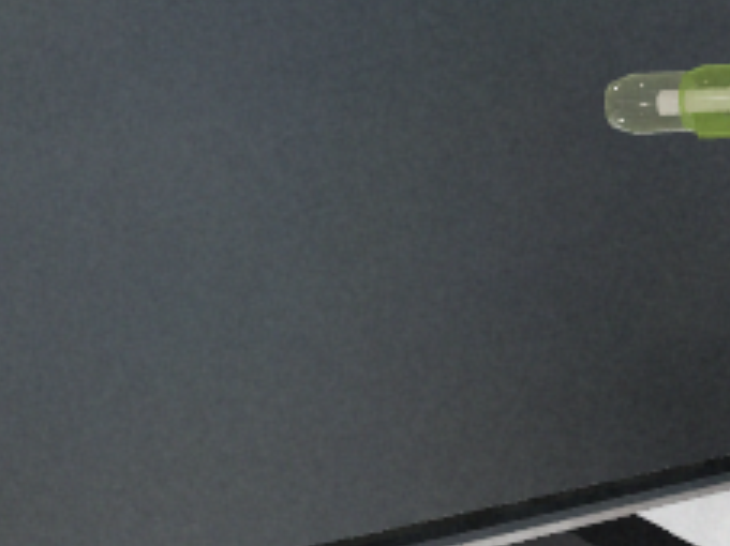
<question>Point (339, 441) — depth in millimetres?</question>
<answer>434 mm</answer>
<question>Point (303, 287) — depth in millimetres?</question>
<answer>418 mm</answer>
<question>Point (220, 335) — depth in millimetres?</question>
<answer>408 mm</answer>
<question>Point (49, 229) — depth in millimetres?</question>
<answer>379 mm</answer>
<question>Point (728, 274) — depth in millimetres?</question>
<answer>492 mm</answer>
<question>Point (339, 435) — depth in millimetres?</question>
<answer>433 mm</answer>
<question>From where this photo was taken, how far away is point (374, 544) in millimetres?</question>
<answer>454 mm</answer>
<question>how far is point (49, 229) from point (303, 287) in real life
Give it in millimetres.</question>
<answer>68 mm</answer>
